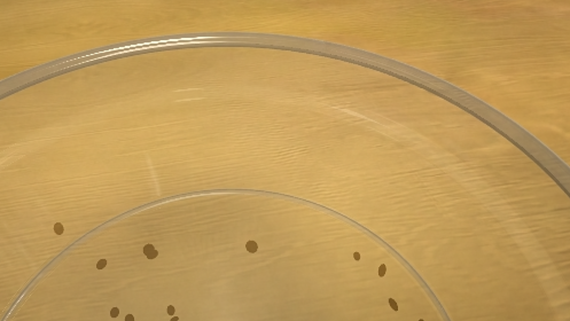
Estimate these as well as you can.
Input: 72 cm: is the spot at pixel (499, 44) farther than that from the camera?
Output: nope
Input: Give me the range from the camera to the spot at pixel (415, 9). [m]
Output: Maybe 0.36 m.
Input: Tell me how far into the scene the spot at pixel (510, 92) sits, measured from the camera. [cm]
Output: Maybe 29 cm.
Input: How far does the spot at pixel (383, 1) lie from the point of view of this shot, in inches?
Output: About 15 in.
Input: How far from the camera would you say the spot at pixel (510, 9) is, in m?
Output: 0.36 m from the camera.
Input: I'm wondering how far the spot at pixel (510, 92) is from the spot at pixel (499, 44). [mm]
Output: About 55 mm, straight-line.
